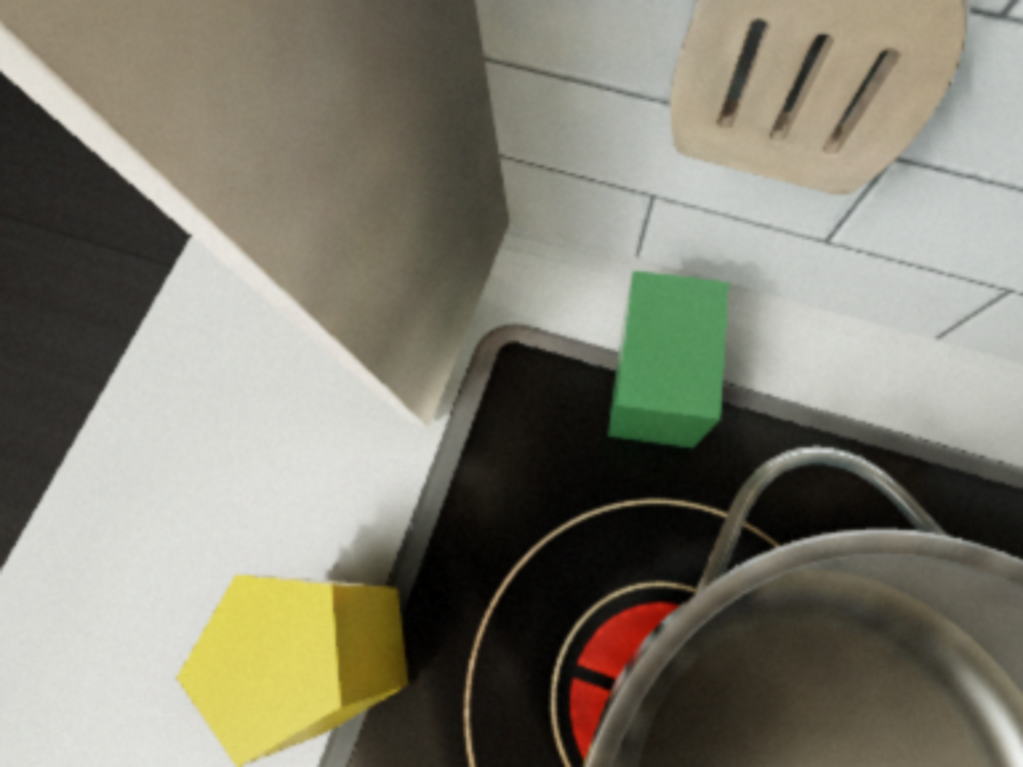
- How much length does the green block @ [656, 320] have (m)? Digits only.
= 0.050
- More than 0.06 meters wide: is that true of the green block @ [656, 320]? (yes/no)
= No.
